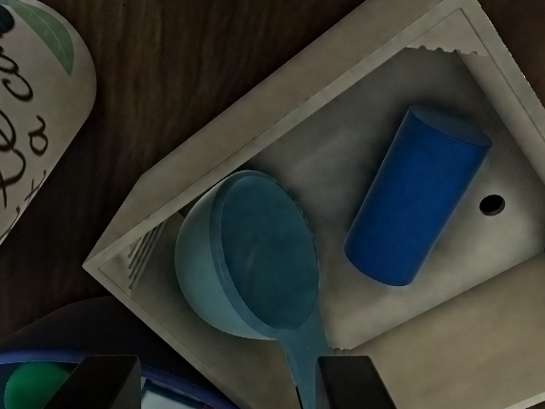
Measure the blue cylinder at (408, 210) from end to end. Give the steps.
Actual size ≈ 6.5 cm
Opposite edges: (374, 280), (456, 116)
Size in pixels = √((456 - 374)² + (280 - 116)²) = 183 px
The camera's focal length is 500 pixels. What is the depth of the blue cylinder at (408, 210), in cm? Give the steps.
Distance from the camera = focal length × actual size / size in pixels = 500 × 6.5 / 183 = 17.8 cm
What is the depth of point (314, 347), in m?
0.176
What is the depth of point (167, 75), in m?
0.190
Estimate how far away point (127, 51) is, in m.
0.187
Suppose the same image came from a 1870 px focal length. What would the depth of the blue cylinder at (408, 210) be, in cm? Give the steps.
Distance from the camera = focal length × actual size / size in pixels = 1870 × 6.5 / 183 = 66.4 cm
